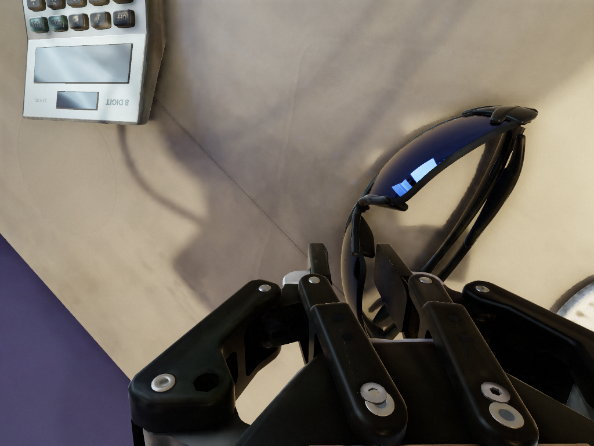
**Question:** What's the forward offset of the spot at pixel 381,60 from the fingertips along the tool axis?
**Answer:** Something like 2.5 cm.

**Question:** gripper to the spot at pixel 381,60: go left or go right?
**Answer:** The answer is right.

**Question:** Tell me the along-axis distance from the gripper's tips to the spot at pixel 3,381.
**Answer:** Looks like 6.3 cm.

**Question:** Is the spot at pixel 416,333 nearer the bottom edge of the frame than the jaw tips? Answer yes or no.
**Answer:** Yes.

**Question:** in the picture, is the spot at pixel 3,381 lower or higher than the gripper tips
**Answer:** In the picture, the spot at pixel 3,381 appears lower than the gripper tips.

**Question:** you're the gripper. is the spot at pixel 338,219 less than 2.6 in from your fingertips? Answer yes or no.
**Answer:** yes

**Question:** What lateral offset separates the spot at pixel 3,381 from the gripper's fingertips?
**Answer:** I'd say 25.5 cm left.

